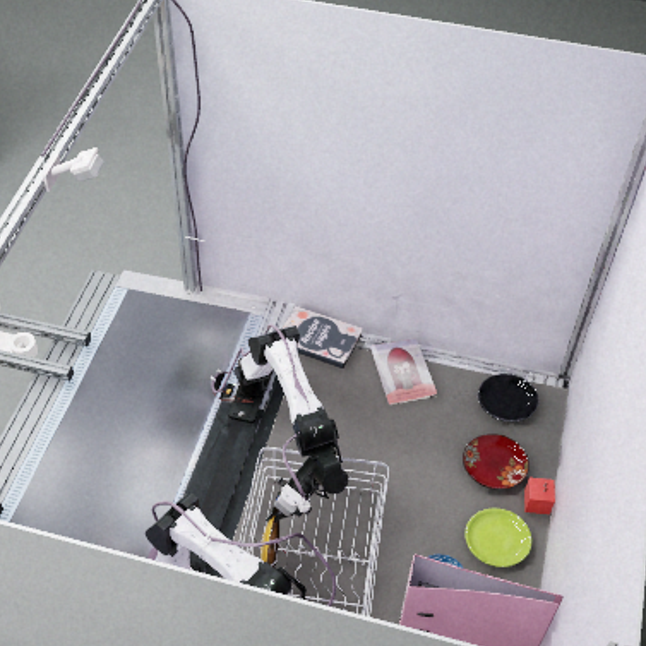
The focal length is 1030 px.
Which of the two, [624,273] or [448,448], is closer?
[624,273]

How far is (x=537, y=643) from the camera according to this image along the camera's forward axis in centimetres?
206.9

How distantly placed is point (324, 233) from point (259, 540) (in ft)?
2.578

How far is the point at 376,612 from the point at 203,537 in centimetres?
58.8

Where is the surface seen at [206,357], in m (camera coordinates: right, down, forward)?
(-0.309, 0.091, 2.715)

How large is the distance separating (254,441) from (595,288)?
2.953ft

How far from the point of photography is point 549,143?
2.234 metres

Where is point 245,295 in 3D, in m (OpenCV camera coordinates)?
(-0.215, -0.076, 2.861)

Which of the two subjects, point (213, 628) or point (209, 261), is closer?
point (213, 628)

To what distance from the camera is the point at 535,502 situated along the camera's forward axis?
7.849 ft

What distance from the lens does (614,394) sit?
6.278ft

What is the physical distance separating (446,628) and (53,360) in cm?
126.8

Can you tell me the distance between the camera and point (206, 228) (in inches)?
106.74

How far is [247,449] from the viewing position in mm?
2522

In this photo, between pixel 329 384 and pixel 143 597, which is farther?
pixel 329 384

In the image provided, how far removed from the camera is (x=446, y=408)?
8.593 ft

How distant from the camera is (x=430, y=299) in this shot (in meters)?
2.682
